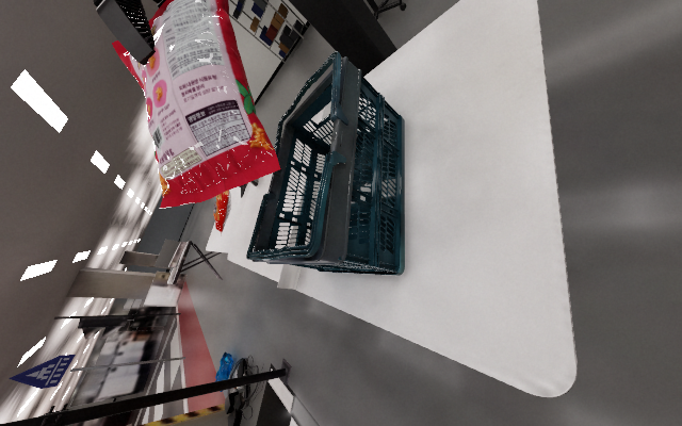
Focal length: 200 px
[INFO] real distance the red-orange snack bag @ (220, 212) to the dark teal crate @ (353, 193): 65.2cm
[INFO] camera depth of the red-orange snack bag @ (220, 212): 71.8cm
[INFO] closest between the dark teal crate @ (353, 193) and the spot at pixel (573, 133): the dark teal crate @ (353, 193)
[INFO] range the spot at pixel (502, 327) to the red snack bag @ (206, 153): 35.0cm
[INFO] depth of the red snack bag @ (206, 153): 20.6cm
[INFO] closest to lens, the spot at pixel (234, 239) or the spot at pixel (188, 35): the spot at pixel (188, 35)
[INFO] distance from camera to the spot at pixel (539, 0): 100.5cm
